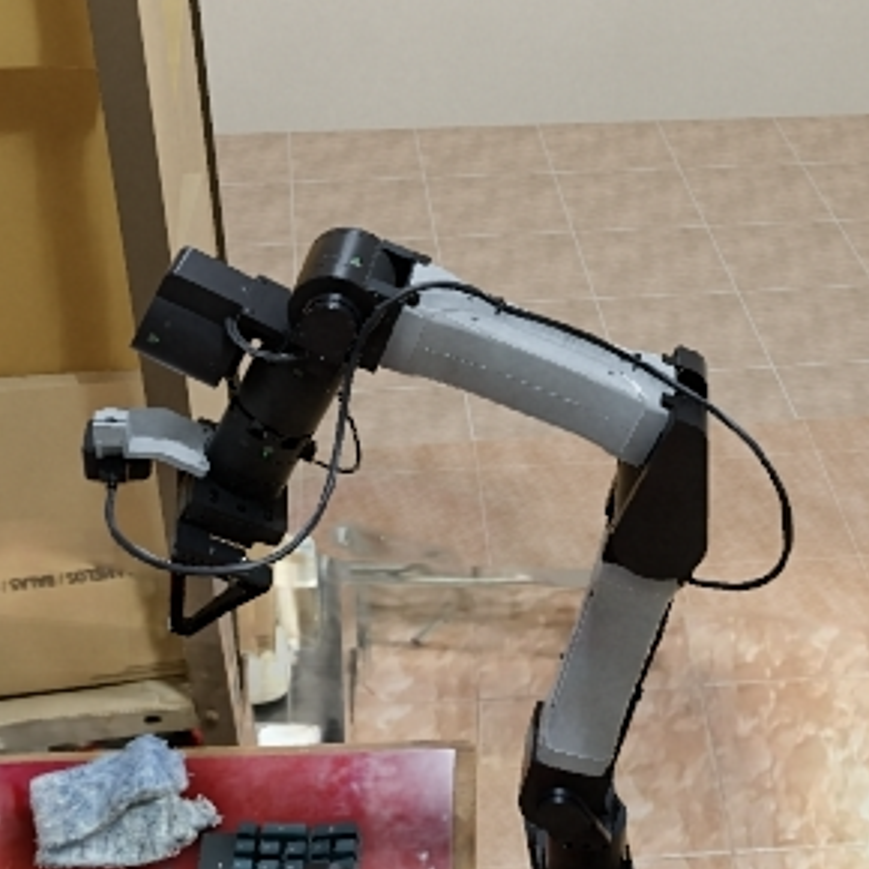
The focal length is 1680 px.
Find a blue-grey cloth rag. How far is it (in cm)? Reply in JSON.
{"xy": [70, 819], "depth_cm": 134.2}
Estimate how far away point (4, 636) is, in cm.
152.9
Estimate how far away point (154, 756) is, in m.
1.380
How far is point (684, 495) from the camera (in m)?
1.066
